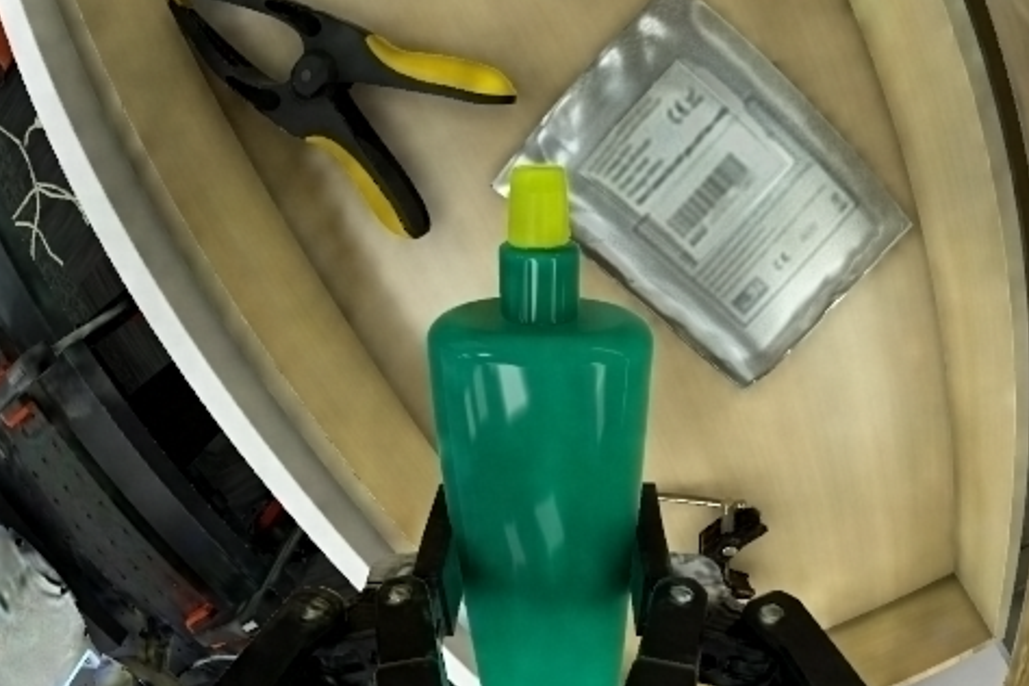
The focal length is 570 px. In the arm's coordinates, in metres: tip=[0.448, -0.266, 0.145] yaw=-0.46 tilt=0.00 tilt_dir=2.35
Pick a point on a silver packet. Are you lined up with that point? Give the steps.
Silver packet: at (680, 111)
Where the gripper would land: (557, 309)
Offset right in the image ≈ 0.059 m
Offset up in the image ≈ 0.108 m
Image right, in the arm's axes = (cos(yaw), sin(yaw)) = (cos(-0.46), sin(-0.46)) = (0.896, -0.444)
Image up, in the arm's axes = (-sin(yaw), cos(yaw)) = (0.444, 0.896)
Move = offset right × image right + offset up × image up = 0.059 × (0.896, -0.444) + 0.108 × (0.444, 0.896) = (0.101, 0.071) m
Goal = tip + move = (0.448, -0.266) + (0.101, 0.071) = (0.549, -0.195) m
Distance to move = √(0.101² + 0.071²) = 0.123 m
Lined up (within 0.02 m)? 0.123 ≥ 0.02, so no
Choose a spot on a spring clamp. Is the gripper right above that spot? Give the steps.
Spring clamp: at (302, 105)
Where the gripper would land: (557, 309)
Offset right in the image ≈ -0.122 m
Offset up in the image ≈ 0.119 m
Image right, in the arm's axes = (cos(yaw), sin(yaw)) = (cos(-0.46), sin(-0.46)) = (0.896, -0.444)
Image up, in the arm's axes = (-sin(yaw), cos(yaw)) = (0.444, 0.896)
Move = offset right × image right + offset up × image up = -0.122 × (0.896, -0.444) + 0.119 × (0.444, 0.896) = (-0.056, 0.161) m
Goal = tip + move = (0.448, -0.266) + (-0.056, 0.161) = (0.392, -0.105) m
Distance to move = √((-0.056)² + 0.161²) = 0.170 m
Lined up (within 0.02 m)? 0.170 ≥ 0.02, so no
